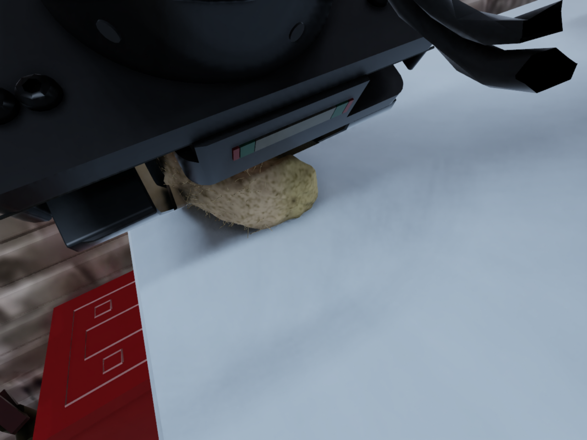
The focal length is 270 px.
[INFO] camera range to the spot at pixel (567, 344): 71 mm
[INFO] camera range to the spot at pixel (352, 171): 146 mm
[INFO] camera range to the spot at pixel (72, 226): 62 mm
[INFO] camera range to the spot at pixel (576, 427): 60 mm
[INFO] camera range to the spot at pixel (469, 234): 103 mm
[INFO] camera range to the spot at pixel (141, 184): 68 mm
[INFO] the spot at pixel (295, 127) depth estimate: 64 mm
